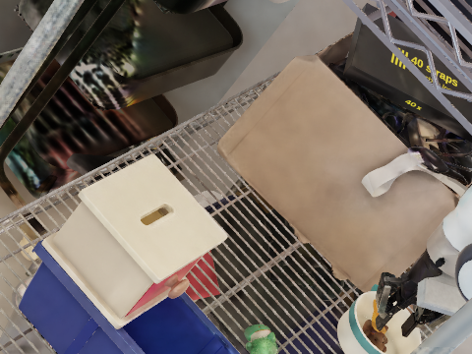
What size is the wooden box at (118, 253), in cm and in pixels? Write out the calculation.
Real size: about 18.5 cm
Endpoints: (80, 288), (188, 191)
Size in the image = sqrt((188 - 80)^2 + (288 - 191)^2) = 145 px
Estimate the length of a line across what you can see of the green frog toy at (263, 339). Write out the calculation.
Real size: about 4.2 cm
Endpoints: (247, 339), (275, 339)
Size in the image = 275 - 247 = 28 px
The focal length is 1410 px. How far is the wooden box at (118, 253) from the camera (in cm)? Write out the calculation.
Distance from the camera = focal length * real size / size in the image = 1410 * 18.5 / 145 = 179.9 cm
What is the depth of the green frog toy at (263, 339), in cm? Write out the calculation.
Distance from the camera = focal length * real size / size in the image = 1410 * 4.2 / 28 = 211.5 cm
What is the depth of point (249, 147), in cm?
229.0
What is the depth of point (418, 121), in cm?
232.5
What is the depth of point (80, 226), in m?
1.74
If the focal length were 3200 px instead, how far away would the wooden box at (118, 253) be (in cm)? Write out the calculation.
Distance from the camera = focal length * real size / size in the image = 3200 * 18.5 / 145 = 408.3 cm
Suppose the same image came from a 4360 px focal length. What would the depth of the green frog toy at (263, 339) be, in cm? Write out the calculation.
Distance from the camera = focal length * real size / size in the image = 4360 * 4.2 / 28 = 654.0 cm
